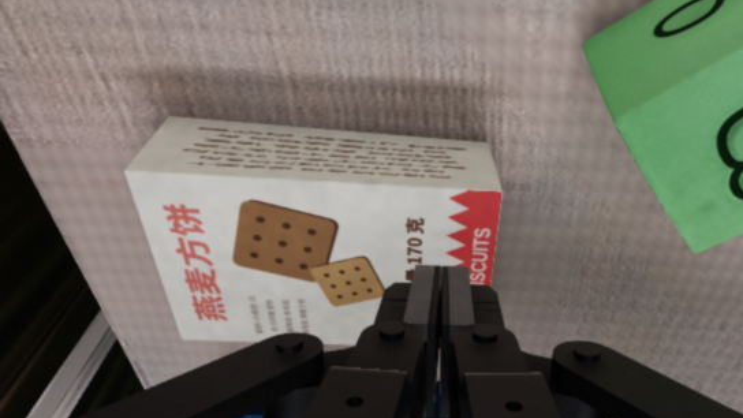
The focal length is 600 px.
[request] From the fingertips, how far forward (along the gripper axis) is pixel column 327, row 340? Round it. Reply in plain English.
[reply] The forward distance from the fingertips along the approach axis to pixel column 327, row 340 is 12 cm.
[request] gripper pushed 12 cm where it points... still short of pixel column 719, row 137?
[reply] no
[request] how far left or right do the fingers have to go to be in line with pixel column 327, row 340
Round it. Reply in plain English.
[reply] The sideways correction needed to align the end effector with pixel column 327, row 340 is 6 cm left.
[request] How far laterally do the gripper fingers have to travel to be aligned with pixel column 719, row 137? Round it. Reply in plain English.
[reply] The horizontal offset in the image from the tool tip to pixel column 719, row 137 is 9 cm right.
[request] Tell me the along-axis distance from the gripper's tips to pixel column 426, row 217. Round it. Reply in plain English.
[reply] The forward offset of pixel column 426, row 217 from the gripper's fingertips along the approach axis is 9 cm.
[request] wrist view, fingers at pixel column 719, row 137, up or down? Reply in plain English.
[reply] In this camera frame, the fingers aim at pixel column 719, row 137 once they move up.
